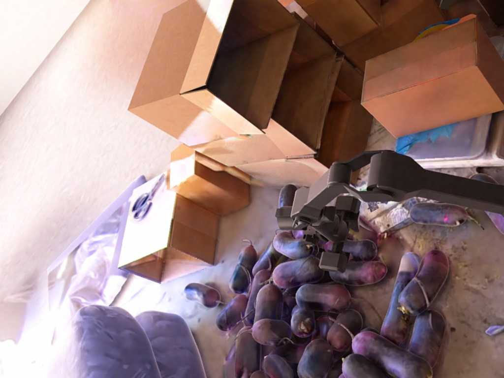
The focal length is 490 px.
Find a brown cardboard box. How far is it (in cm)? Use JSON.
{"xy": [466, 65], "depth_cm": 98.9}
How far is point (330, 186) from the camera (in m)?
0.88
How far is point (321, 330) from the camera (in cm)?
122.5
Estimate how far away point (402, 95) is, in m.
1.10
